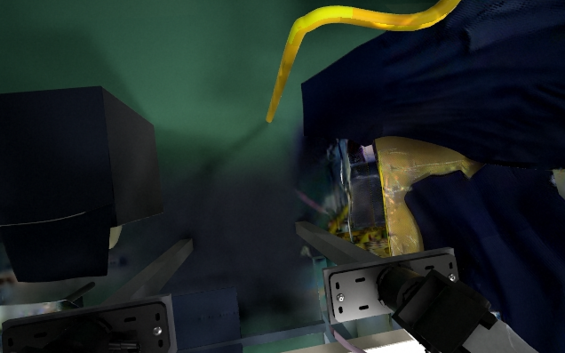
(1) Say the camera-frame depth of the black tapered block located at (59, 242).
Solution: 61.7cm
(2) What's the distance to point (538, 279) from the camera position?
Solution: 54.2cm
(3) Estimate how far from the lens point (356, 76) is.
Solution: 54.8cm
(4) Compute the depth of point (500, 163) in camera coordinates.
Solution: 74.6cm
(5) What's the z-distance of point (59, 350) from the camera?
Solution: 35.2cm
